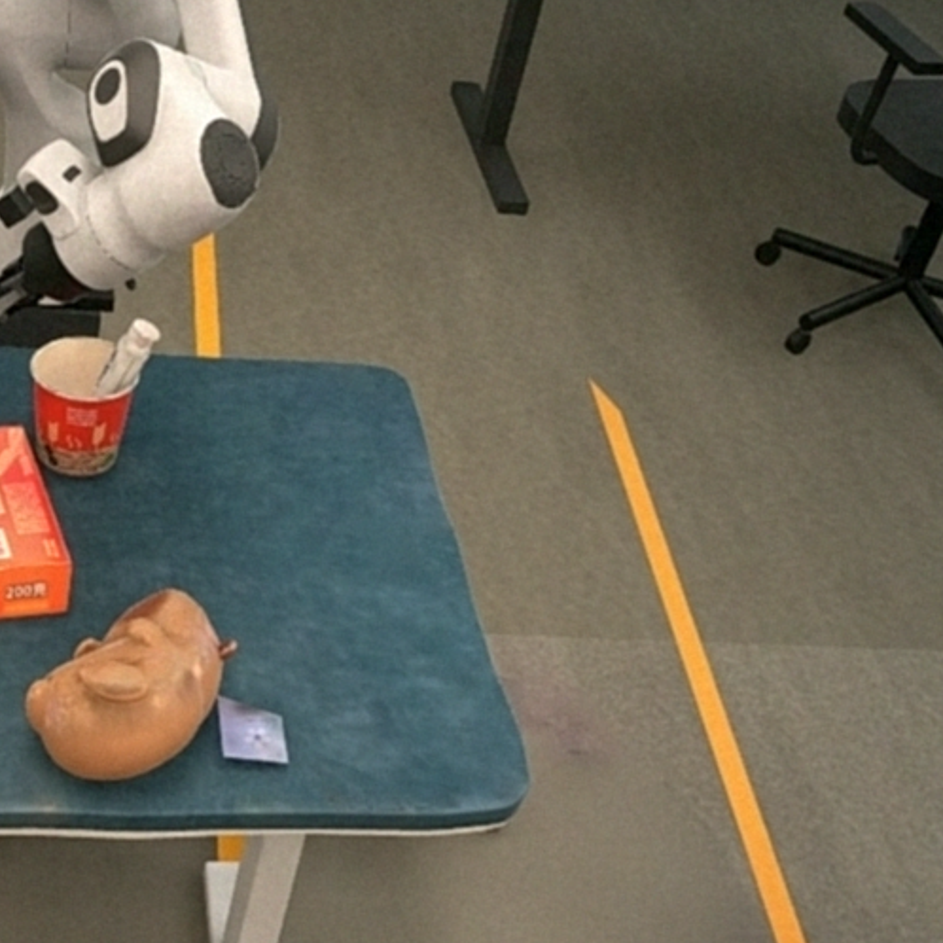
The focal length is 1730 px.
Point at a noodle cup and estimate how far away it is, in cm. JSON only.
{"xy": [57, 373], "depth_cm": 186.3}
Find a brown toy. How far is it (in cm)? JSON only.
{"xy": [146, 712], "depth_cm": 145.3}
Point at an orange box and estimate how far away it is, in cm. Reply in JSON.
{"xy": [23, 542], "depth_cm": 168.1}
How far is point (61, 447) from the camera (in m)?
1.826
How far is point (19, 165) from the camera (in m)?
1.982
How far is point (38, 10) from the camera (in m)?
1.851
